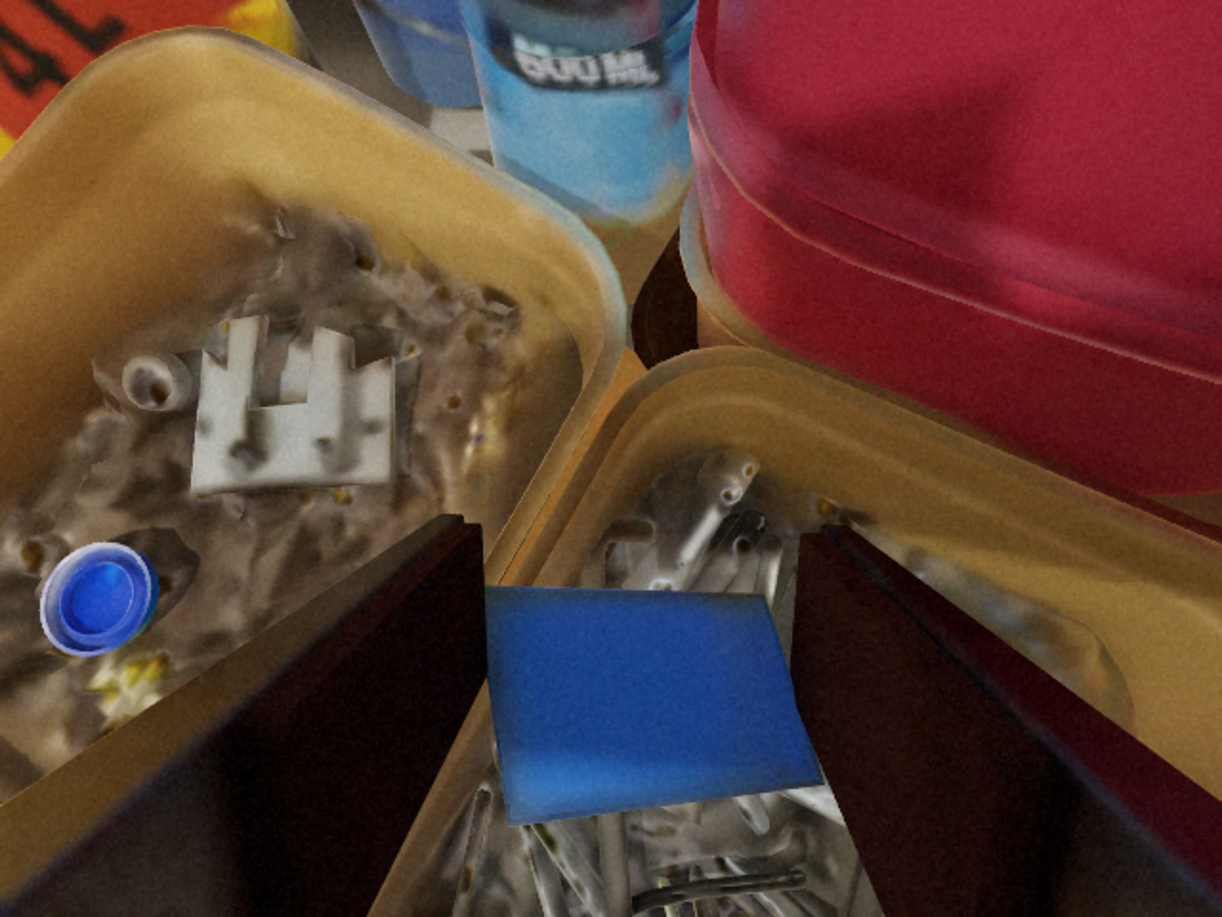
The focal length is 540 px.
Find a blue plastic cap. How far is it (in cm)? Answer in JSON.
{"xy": [125, 581], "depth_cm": 14.9}
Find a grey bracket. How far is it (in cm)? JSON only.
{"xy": [325, 447], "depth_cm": 15.6}
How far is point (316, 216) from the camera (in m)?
0.184
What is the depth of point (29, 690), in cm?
14.3
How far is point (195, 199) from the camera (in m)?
0.166
